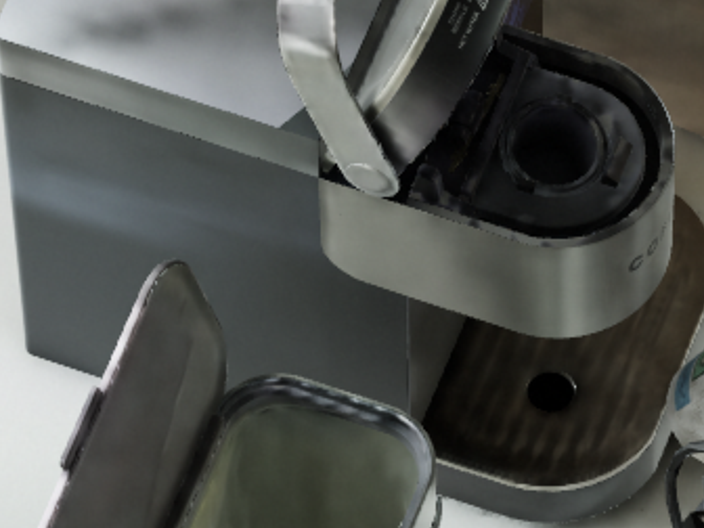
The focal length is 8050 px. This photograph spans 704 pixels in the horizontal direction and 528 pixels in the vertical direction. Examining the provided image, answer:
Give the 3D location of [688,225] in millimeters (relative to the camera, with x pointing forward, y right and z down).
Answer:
(4308, 180, -21)

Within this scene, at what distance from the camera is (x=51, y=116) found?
4085mm

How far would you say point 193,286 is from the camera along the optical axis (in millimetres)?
4005

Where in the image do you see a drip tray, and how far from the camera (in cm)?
[537, 506], 424.5 cm

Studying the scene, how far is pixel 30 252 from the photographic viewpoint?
13.838ft

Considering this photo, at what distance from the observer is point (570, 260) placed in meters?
4.02

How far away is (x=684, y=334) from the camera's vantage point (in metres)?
4.27

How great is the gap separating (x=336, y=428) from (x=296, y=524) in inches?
4.16

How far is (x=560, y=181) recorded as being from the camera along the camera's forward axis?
13.374ft

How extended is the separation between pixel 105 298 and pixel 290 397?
0.648 feet

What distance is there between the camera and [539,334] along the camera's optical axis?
408.7cm

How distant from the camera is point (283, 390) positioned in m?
4.06

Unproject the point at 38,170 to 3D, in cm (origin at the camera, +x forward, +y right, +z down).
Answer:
(413.9, -16.1, -4.8)

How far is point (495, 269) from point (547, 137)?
0.264 ft
